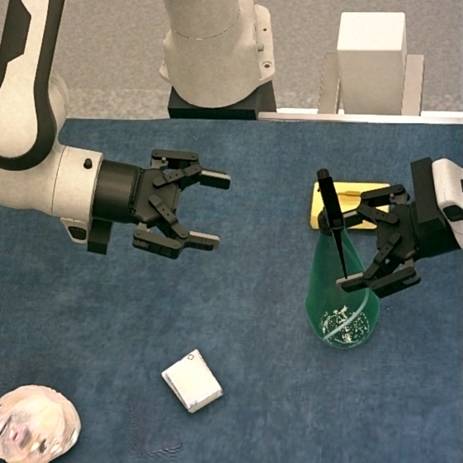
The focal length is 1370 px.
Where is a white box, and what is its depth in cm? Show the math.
Location: (193, 389)
Endpoints: (178, 361), (207, 404)
Size in pixels = √((207 - 178)² + (404 - 361)²) = 52 px
Actual size ≈ 7.2 cm
Distance = focal length · actual size / size in pixels = 1370 · 7.2 / 52 = 189.7 cm
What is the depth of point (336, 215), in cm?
158.8
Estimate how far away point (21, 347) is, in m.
1.935
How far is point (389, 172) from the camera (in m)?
2.018
